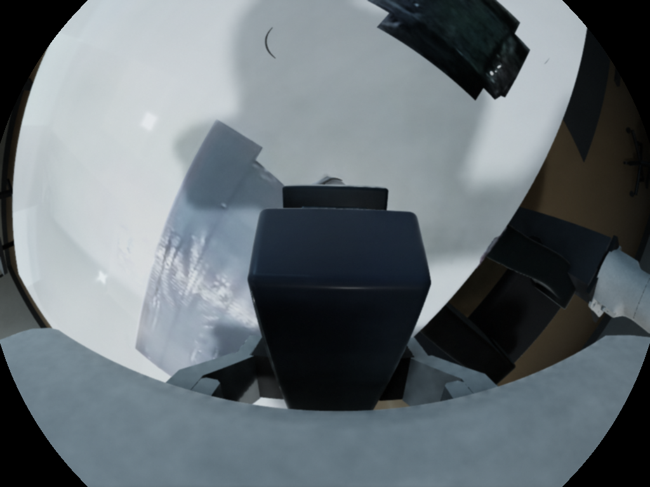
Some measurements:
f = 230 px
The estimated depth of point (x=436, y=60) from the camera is 13 cm.
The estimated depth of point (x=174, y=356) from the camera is 23 cm.
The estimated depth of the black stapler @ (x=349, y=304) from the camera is 4 cm.
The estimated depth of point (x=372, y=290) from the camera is 4 cm.
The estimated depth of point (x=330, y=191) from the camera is 8 cm.
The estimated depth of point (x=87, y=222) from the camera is 18 cm.
